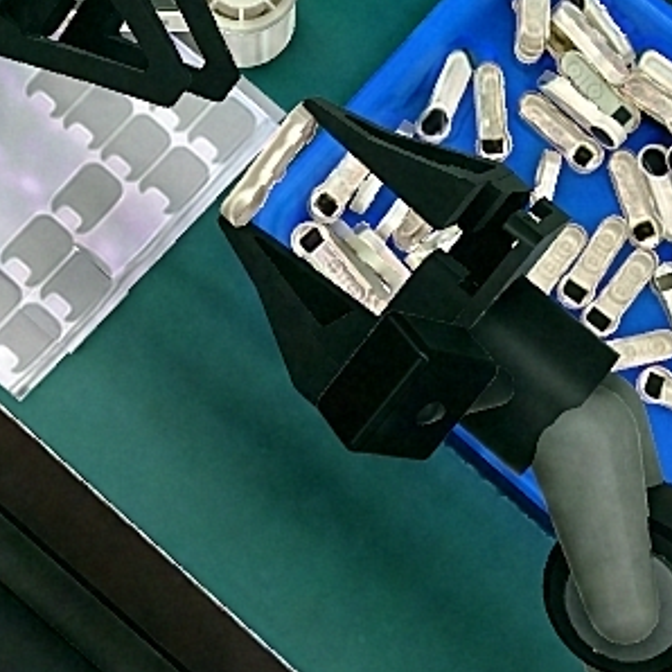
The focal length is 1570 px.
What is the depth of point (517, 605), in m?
0.766
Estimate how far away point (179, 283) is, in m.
0.803
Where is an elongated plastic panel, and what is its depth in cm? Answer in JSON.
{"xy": [298, 122], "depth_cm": 57.9}
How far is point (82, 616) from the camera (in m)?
1.257
